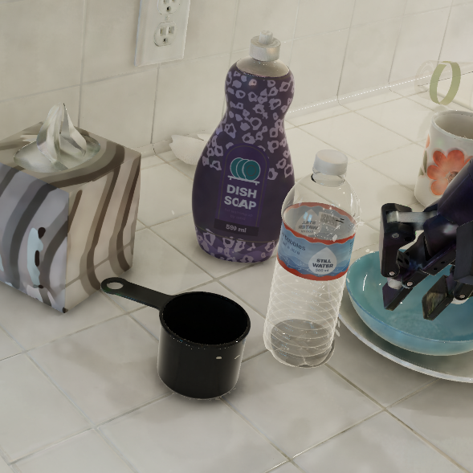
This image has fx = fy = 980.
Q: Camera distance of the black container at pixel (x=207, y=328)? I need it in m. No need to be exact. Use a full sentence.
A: The photo places the black container at pixel (x=207, y=328) at a depth of 0.87 meters.
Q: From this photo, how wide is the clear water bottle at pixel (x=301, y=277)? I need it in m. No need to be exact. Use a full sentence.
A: Width-wise, the clear water bottle at pixel (x=301, y=277) comes in at 0.06 meters.
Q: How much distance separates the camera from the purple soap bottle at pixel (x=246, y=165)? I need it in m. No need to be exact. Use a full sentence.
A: The scene depth at the purple soap bottle at pixel (x=246, y=165) is 0.97 meters.
